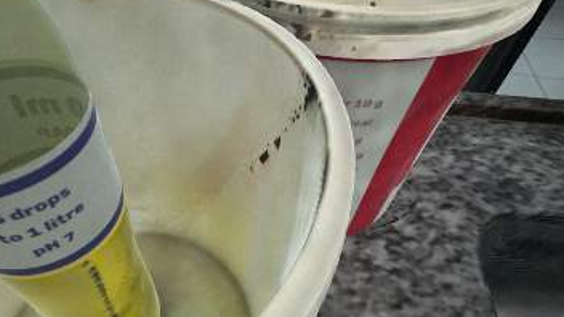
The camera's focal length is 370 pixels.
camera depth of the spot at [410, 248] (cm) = 28.3
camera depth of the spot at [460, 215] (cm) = 31.2
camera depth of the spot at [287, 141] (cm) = 13.2
